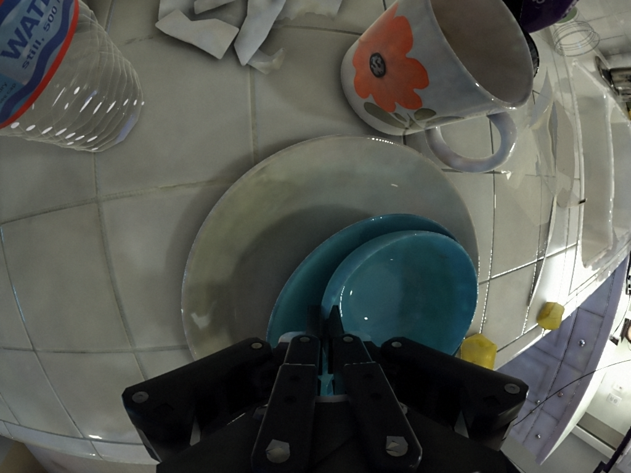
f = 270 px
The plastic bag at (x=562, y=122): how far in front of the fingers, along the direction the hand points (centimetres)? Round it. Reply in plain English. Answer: Counting only the direction the gripper points, the plastic bag at (x=562, y=122) is ahead of the jaw tips by 15 cm.
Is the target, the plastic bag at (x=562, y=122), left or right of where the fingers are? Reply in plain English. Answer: Relative to the end effector, the plastic bag at (x=562, y=122) falls on the right.
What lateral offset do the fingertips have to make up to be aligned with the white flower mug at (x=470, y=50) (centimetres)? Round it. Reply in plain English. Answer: To line the gripper up with the white flower mug at (x=470, y=50), it needs to move 10 cm right.
